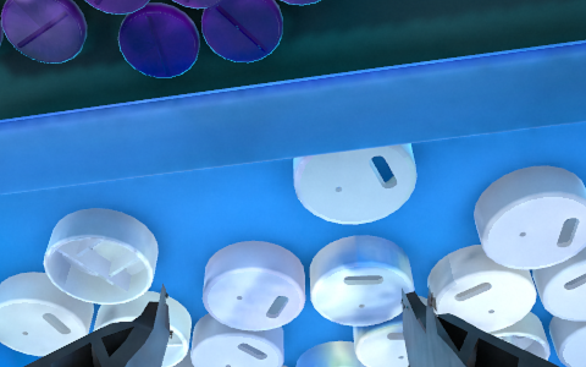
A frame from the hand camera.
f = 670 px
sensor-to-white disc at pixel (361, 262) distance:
14.1 cm
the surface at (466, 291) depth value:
15.2 cm
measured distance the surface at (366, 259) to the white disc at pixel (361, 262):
0.1 cm
